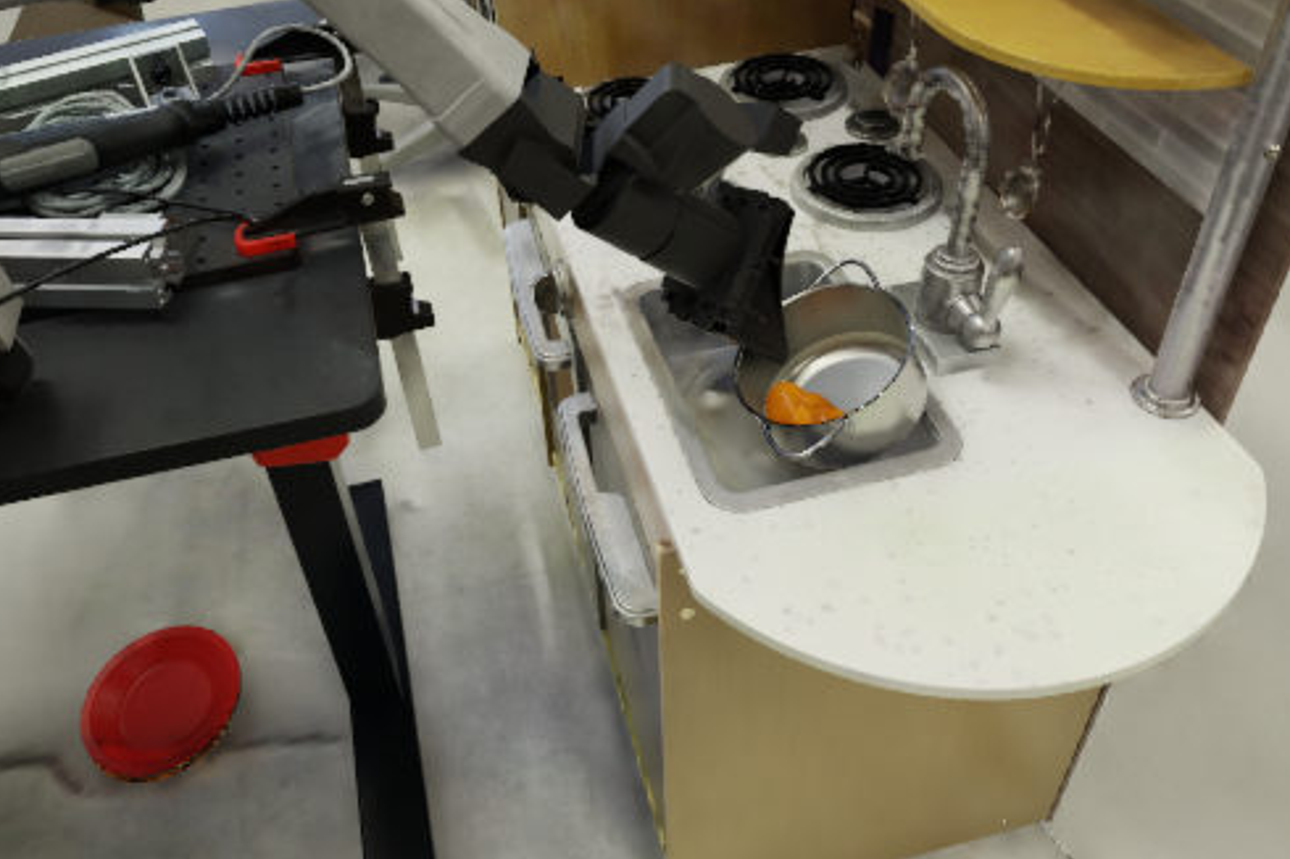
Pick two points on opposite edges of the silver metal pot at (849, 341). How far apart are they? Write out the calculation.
Physical size ≈ 12.4 cm
Edges: (763, 429), (910, 321)
Size in pixels = √((910 − 763)² + (429 − 321)²) = 182 px
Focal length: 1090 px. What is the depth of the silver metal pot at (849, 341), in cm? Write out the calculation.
Depth = focal length × physical size / size in pixels = 1090 × 12.4 / 182 = 74.3 cm
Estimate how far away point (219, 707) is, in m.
1.22
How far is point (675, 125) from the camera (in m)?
0.65
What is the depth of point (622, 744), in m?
1.19
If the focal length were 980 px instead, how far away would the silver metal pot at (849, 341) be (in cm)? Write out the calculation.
Depth = focal length × physical size / size in pixels = 980 × 12.4 / 182 = 66.8 cm
